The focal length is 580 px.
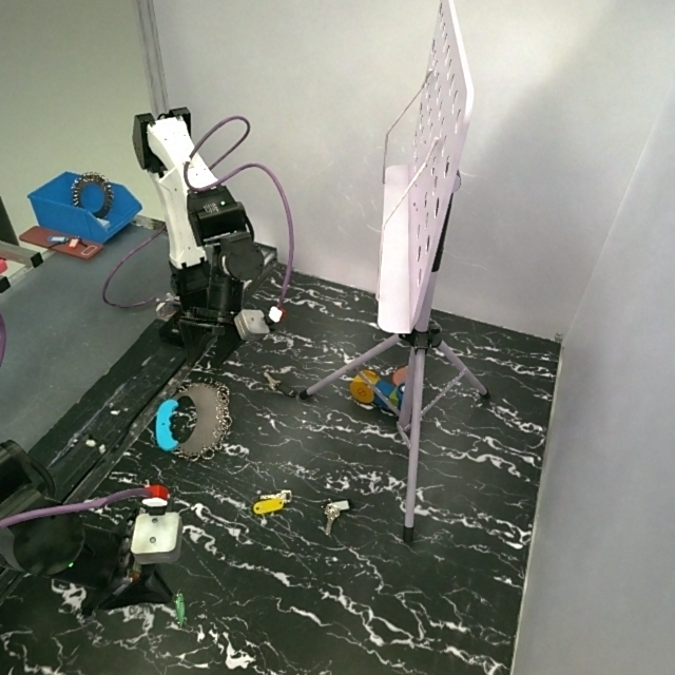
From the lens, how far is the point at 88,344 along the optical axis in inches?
48.59

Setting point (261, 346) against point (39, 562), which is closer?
point (39, 562)

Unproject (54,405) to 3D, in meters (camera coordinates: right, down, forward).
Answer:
(-0.540, 0.130, 1.108)

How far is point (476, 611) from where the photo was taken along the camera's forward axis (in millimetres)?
855

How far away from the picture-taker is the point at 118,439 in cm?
107.5

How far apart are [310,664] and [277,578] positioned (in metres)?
0.13

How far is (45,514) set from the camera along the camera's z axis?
1.588 ft

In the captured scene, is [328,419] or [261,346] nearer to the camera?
[328,419]

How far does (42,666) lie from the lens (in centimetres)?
77.9

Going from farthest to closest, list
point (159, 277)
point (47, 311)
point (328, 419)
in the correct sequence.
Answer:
point (159, 277) > point (47, 311) > point (328, 419)

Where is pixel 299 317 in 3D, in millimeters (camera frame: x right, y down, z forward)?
(-88, -44, 1323)

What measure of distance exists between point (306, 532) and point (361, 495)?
0.12 metres

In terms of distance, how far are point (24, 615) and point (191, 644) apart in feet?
0.80

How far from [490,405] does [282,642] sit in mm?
588

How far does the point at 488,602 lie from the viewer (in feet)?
2.84

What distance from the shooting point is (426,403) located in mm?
1148

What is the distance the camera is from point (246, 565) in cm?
89.2
